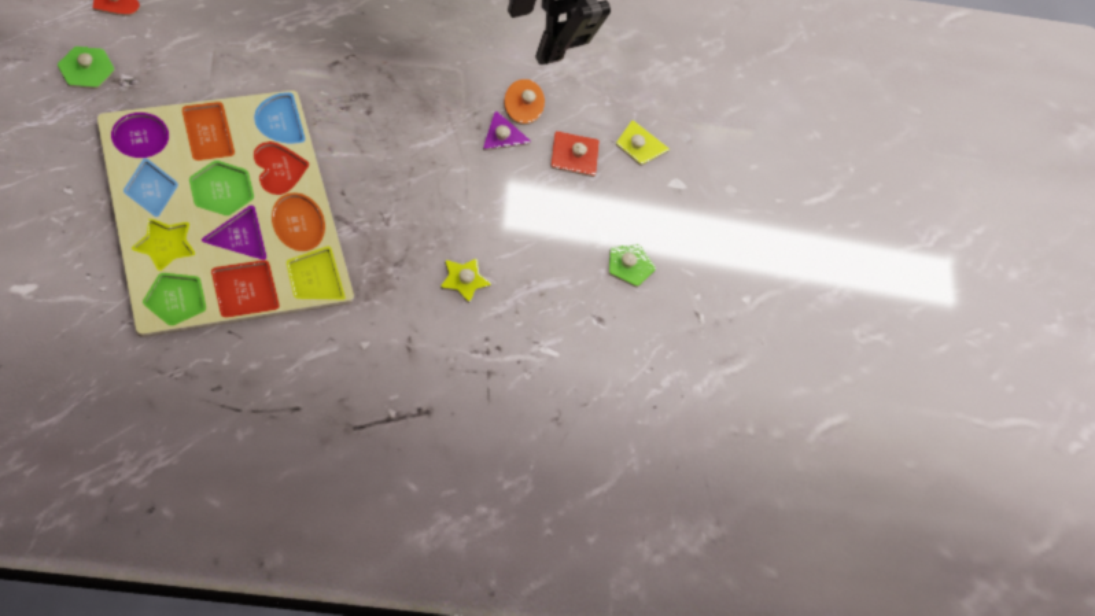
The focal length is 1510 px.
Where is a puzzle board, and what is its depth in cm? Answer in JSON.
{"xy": [222, 214], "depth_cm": 127.8}
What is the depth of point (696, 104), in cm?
143.6
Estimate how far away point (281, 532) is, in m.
1.13
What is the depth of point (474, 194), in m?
1.34
